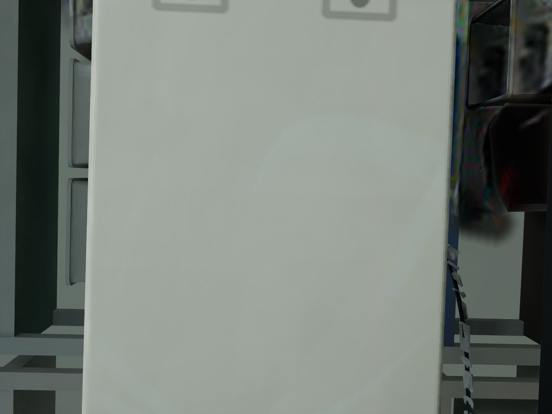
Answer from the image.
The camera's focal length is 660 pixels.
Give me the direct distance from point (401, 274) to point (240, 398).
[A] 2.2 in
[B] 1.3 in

[B]

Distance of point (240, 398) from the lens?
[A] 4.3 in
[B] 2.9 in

[A]

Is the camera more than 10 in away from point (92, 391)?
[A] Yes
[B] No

[B]

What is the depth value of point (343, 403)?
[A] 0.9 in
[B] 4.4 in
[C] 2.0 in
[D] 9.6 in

[B]

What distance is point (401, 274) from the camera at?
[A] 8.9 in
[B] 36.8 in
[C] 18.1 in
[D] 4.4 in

[D]

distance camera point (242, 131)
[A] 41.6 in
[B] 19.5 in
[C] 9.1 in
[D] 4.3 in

[D]

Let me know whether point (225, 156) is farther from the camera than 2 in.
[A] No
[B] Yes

[B]

